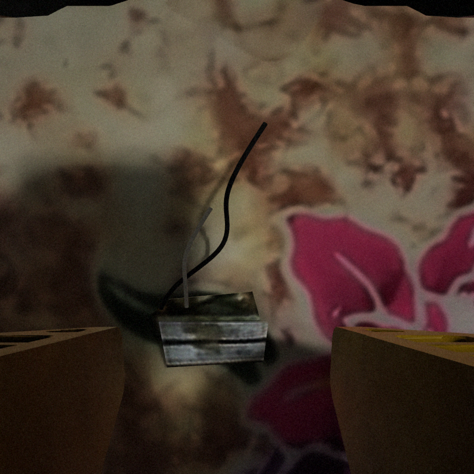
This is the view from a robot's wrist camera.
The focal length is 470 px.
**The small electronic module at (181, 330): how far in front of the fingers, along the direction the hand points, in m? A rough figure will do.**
0.02 m ahead.

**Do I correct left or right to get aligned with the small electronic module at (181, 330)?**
Left, as far as I can tell.

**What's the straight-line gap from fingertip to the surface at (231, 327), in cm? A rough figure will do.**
Estimated at 2 cm.

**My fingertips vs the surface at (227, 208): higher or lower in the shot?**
The fingertips are lower in the shot.

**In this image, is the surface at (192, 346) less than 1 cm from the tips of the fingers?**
No

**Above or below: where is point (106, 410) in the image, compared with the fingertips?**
In the image, point (106, 410) is below the fingertips.

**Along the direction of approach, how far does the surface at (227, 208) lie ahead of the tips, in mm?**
I'd say 18 mm.

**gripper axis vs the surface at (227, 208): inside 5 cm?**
Yes

